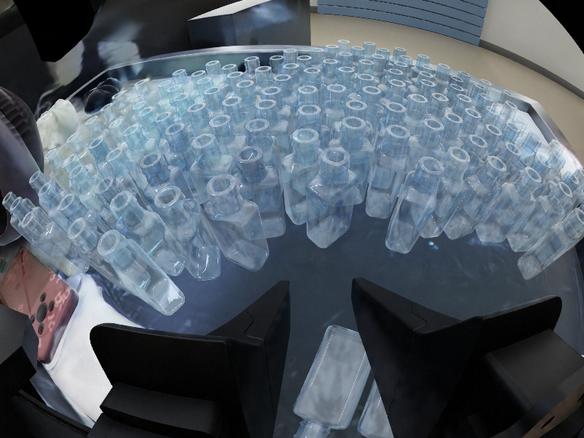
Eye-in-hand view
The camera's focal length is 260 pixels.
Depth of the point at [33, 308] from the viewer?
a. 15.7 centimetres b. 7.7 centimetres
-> a. 15.7 centimetres
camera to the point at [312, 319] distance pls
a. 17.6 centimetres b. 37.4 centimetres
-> a. 17.6 centimetres
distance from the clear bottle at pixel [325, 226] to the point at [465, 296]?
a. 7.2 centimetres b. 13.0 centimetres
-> b. 13.0 centimetres
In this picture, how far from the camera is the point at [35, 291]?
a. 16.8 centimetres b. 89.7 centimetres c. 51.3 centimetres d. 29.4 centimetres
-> a. 16.8 centimetres
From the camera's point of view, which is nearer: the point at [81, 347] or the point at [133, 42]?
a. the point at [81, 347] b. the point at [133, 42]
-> a. the point at [81, 347]
